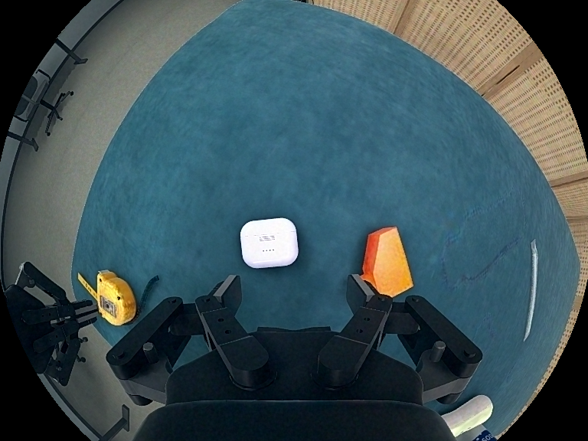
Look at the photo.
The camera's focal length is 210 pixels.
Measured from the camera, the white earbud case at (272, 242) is 7 inches away.
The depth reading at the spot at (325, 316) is 8 inches.
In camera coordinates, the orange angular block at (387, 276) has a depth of 7 inches.
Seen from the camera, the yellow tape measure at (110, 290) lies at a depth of 7 inches.
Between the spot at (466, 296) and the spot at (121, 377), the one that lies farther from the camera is the spot at (466, 296).
